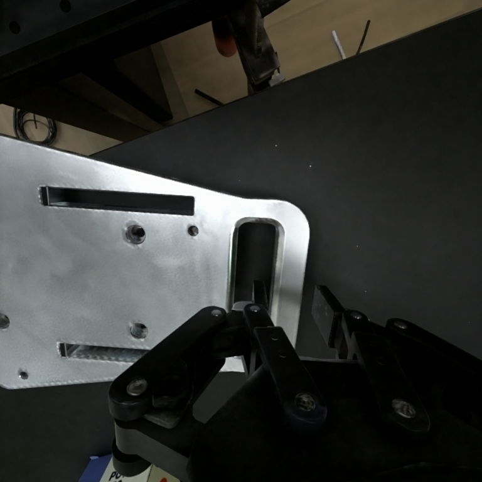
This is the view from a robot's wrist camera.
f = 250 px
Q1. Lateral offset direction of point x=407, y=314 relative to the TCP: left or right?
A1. Right.

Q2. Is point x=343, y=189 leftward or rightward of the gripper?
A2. Right.

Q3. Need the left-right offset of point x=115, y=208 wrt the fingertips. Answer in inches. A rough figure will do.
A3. Left 4 inches.

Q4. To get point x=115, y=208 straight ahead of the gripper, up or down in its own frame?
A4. Up.

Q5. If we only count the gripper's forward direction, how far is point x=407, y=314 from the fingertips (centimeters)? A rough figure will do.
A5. 2 centimeters.

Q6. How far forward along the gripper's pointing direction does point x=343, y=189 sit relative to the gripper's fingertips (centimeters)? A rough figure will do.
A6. 2 centimeters.

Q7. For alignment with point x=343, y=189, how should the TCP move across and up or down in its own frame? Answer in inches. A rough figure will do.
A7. Right 2 inches / up 3 inches.

